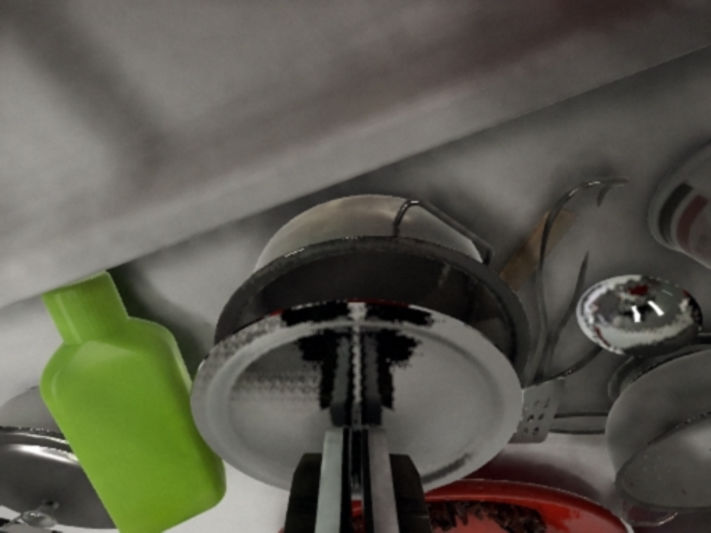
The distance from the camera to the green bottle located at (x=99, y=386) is 12.0 cm.
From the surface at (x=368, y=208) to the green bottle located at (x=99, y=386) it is 11.4 cm.
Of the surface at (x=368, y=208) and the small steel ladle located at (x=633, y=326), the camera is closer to the surface at (x=368, y=208).
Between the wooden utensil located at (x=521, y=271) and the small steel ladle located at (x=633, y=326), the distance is 4.4 cm.
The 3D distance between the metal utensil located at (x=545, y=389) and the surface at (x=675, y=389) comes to 4.5 cm.
